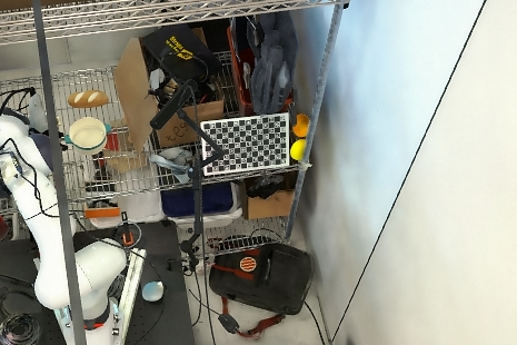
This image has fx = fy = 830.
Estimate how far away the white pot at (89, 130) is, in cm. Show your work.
Real span: about 13.2 cm
Edge pixels: (70, 128), (105, 143)
Span in the image = sqrt((105 - 70)^2 + (143 - 128)^2) = 38 px
Depth = focal length * real span / span in the image = 830 * 13.2 / 38 = 288.3 cm
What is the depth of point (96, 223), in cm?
319.7
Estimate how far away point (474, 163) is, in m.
1.803
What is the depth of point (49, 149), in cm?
216.5
